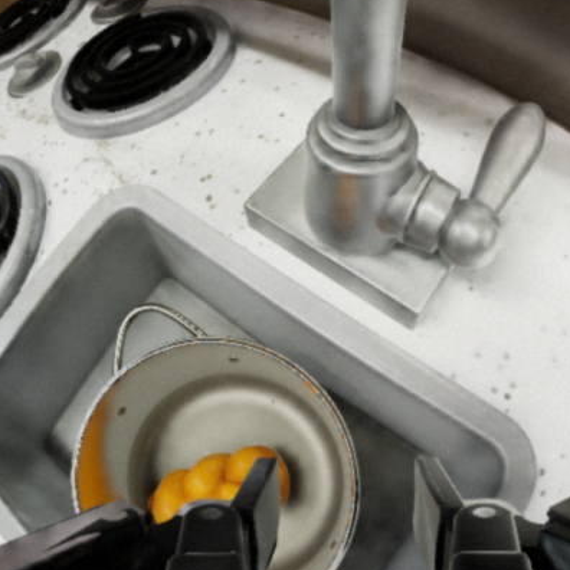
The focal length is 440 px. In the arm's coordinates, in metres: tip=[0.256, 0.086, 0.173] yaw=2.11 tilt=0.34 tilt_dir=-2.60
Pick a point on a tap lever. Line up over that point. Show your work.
Tap lever: at (467, 245)
Spot straight below the gripper: (345, 482)
Gap right in the image ≈ 0.041 m
Gap up in the image ≈ 0.078 m
Image right, in the arm's axes = (cos(yaw), sin(yaw)) = (cos(2.11), sin(2.11)) = (-0.513, 0.858)
Image up, in the arm's axes = (-sin(yaw), cos(yaw)) = (-0.858, -0.513)
Move = gap right × image right + gap up × image up = 0.041 × (-0.513, 0.858) + 0.078 × (-0.858, -0.513) = (-0.088, -0.005) m
Goal = tip + move = (0.256, 0.086) + (-0.088, -0.005) = (0.168, 0.081) m
Distance to move = √((-0.088)² + (-0.005)²) = 0.088 m
Lined up already (within 0.02 m)? 0.088 ≥ 0.02, so no
